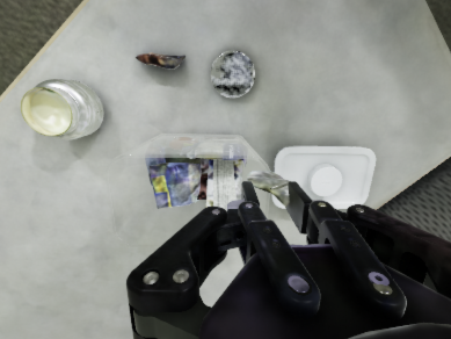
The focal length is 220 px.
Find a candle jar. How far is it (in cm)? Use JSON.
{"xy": [59, 98], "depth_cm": 27.9}
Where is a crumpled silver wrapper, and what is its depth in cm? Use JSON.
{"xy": [256, 178], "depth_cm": 17.2}
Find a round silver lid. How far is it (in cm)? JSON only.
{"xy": [240, 74], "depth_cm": 31.6}
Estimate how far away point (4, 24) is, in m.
0.665
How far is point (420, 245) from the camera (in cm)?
9.3
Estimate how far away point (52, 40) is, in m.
0.301
